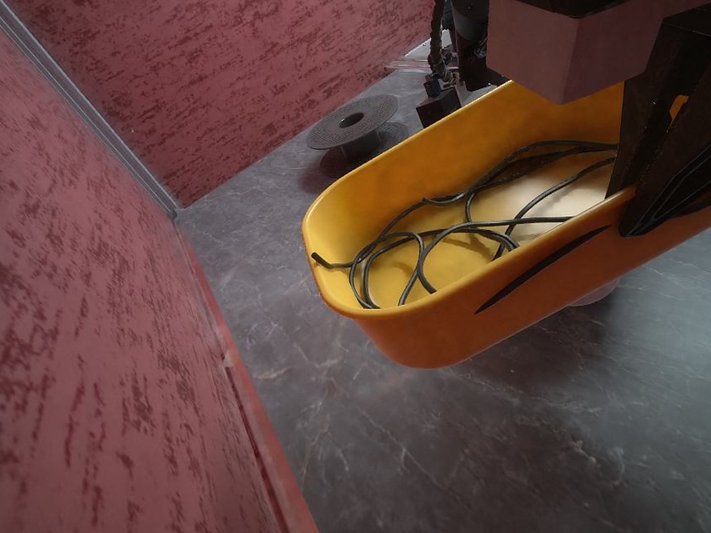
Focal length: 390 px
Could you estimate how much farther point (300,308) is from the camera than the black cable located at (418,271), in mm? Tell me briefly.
Point (300,308) sits deeper in the scene than the black cable located at (418,271), by 318 mm.
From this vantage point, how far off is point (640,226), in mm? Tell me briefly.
Seen from the camera, point (640,226) lies at a depth of 170 mm.
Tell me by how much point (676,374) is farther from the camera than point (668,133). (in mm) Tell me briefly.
Point (676,374) is farther from the camera than point (668,133) by 166 mm.
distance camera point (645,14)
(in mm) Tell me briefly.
Seen from the camera, point (645,14) lies at a depth of 86 mm.
